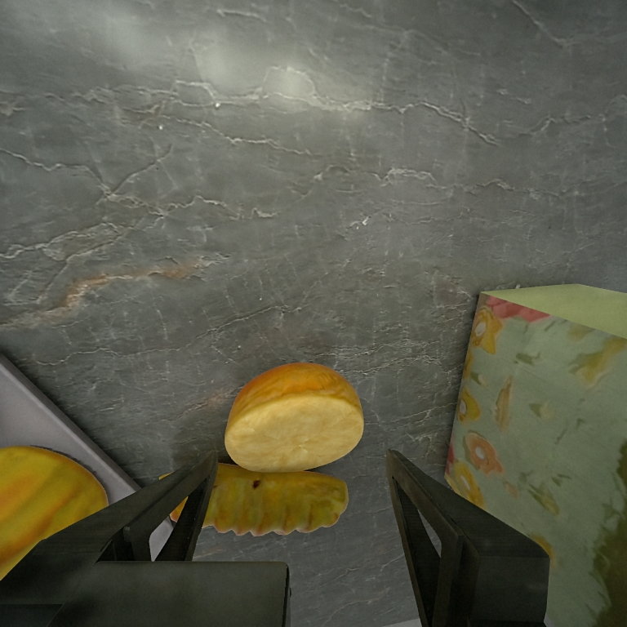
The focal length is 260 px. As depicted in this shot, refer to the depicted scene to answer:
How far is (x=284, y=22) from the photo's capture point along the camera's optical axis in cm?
14.3

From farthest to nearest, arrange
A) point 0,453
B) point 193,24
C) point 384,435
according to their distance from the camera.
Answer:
1. point 384,435
2. point 0,453
3. point 193,24

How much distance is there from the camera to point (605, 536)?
0.140 meters

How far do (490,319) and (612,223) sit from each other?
15.6 cm

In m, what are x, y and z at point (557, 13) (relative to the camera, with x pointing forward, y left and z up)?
(0.172, -0.161, 0.199)

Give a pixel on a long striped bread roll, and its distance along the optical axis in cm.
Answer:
(264,513), 17.6 cm

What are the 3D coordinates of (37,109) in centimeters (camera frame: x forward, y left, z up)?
(13.2, 14.1, 10.4)

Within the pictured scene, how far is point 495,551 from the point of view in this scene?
0.228 feet

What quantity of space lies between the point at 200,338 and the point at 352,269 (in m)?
0.121

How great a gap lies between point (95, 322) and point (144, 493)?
4.76 inches

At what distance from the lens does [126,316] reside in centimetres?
17.0

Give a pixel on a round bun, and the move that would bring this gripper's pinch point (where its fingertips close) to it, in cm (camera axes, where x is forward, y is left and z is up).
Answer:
(285, 428), offset (1.1, 1.1, 1.6)

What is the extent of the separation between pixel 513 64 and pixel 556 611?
37.2 cm

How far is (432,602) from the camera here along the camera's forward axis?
99 millimetres

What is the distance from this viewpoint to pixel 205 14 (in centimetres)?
13.5

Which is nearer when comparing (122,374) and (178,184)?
(178,184)

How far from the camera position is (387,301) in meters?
0.208

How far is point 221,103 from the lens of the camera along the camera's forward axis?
0.147 metres

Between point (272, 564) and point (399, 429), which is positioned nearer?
point (272, 564)
